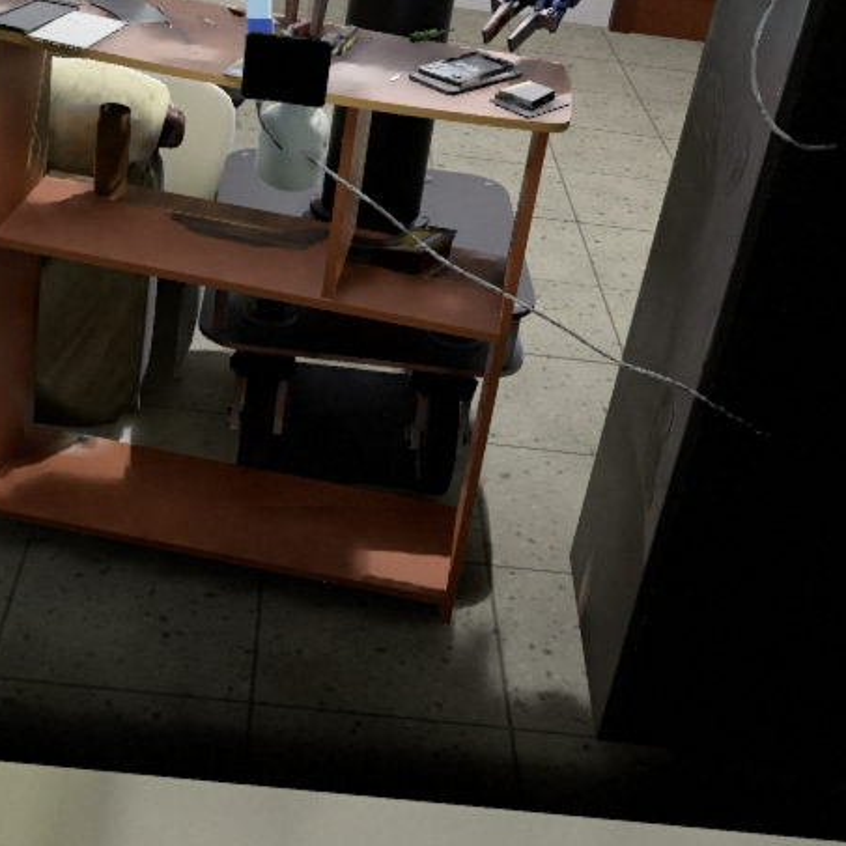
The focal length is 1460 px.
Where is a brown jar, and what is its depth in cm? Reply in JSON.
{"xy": [112, 185], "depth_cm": 200.2}
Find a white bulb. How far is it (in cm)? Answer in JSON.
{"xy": [279, 120], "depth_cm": 149.7}
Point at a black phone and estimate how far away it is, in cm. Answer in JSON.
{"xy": [465, 64], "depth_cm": 180.4}
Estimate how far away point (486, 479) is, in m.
2.360
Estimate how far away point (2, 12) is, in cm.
174.9
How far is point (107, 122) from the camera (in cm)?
196.6
